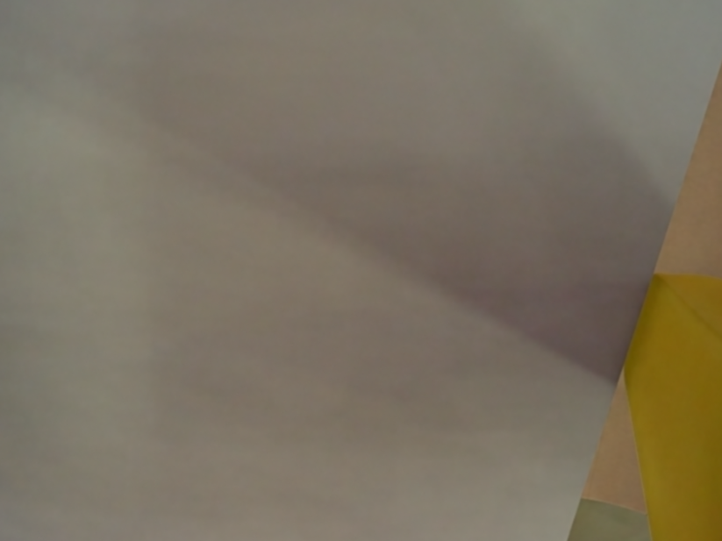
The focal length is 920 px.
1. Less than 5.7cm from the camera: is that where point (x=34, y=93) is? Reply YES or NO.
NO
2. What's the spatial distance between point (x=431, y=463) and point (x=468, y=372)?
About 1.6cm, straight-line.
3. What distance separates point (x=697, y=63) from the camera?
Looks like 7.3cm.
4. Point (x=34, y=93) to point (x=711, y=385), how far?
Just about 6.0cm.
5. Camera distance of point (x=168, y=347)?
Approximately 9.3cm.
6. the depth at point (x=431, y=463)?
Estimated at 10.7cm.
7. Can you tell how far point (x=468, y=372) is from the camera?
Depth: 9.7cm.
